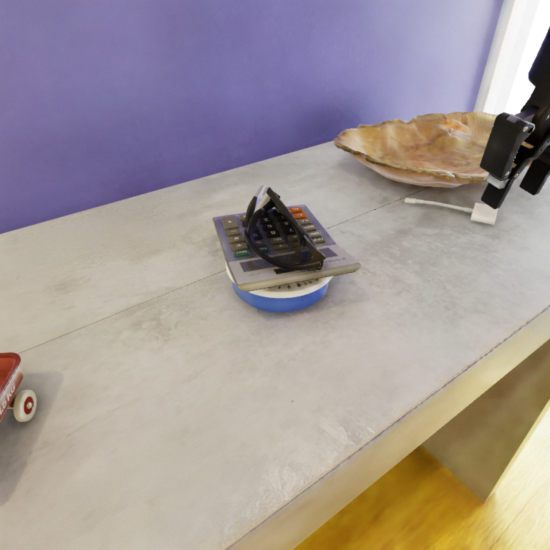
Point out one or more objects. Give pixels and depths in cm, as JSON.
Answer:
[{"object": "small white video adapter", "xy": [481, 214], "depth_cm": 48.7}, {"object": "brown bowl", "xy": [410, 144], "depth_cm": 64.8}]

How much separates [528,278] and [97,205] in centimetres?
52.6

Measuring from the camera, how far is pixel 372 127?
2.088ft

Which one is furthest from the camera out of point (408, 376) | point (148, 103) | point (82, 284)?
point (148, 103)

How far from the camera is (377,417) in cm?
28.4

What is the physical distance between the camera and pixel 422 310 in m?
0.37

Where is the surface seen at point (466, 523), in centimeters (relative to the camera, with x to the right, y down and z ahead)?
(42.9, 55.6, 91.9)

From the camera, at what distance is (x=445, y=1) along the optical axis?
77.1cm

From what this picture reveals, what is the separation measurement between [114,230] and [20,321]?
0.16 metres

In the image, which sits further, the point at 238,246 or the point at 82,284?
the point at 82,284

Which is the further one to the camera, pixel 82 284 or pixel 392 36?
pixel 392 36

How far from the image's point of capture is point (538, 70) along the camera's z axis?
368 millimetres

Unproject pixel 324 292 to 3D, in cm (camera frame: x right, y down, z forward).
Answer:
(4.6, 1.6, 38.5)

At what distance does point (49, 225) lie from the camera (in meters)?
0.50

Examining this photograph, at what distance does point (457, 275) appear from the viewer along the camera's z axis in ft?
1.34

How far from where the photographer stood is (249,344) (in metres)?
0.34

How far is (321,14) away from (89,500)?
681mm

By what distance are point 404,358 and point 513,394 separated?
0.58m
